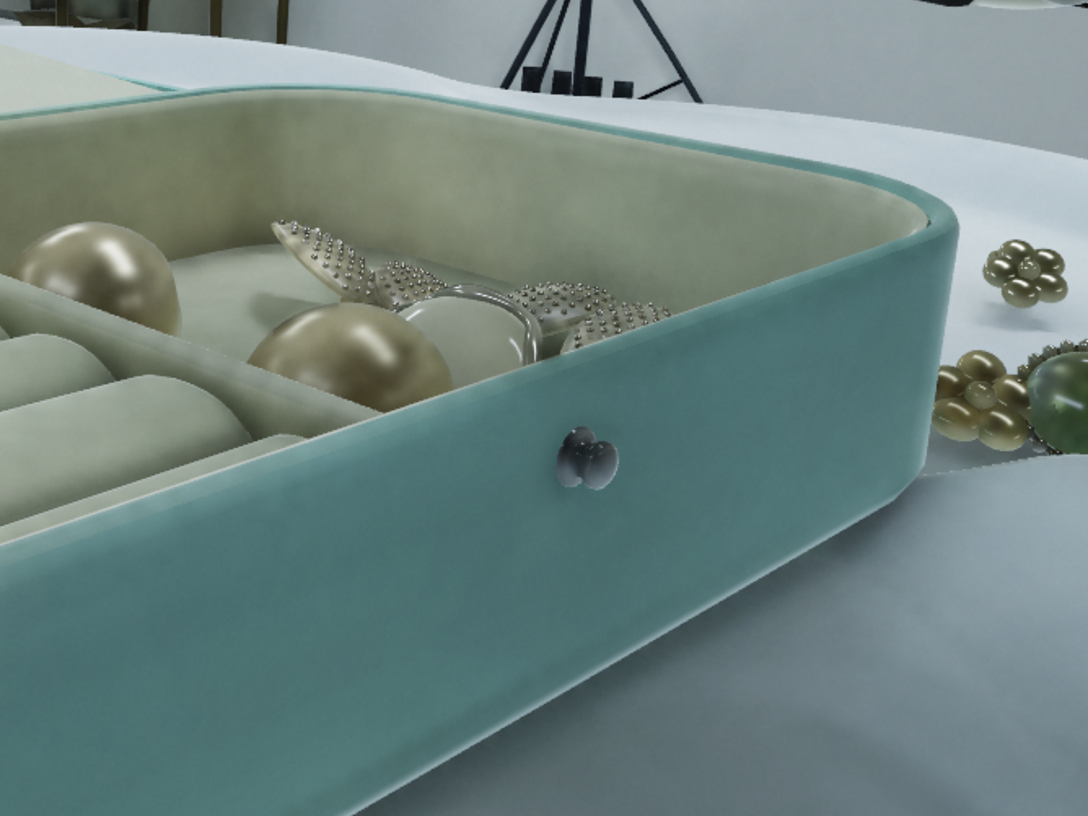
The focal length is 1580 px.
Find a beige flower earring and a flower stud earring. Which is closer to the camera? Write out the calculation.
Beige flower earring: at (984, 386), depth: about 18.2 cm
Flower stud earring: at (1013, 263), depth: about 23.1 cm
Depths: 18.2 < 23.1
Closer to the camera: beige flower earring
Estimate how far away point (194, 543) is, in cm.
8.8
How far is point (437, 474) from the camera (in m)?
0.103
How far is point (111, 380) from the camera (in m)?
0.124
